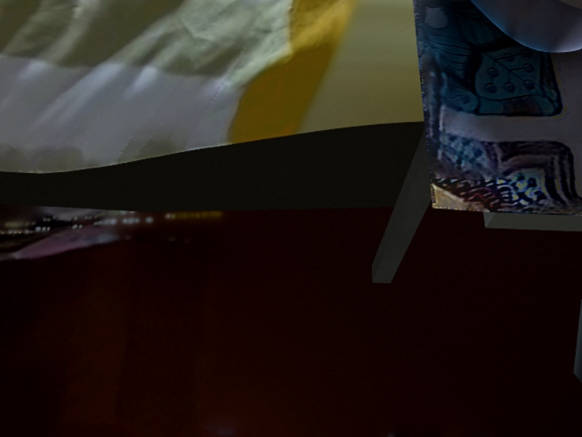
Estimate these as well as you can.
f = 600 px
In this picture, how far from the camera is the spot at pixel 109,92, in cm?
about 61.8 cm
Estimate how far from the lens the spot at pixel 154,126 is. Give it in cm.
about 66.5 cm
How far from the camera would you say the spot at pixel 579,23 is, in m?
about 0.273 m
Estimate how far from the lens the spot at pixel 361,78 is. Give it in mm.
about 624 mm
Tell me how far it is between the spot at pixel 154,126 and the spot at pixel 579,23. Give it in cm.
about 48.4 cm
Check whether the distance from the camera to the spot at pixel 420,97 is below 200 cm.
yes
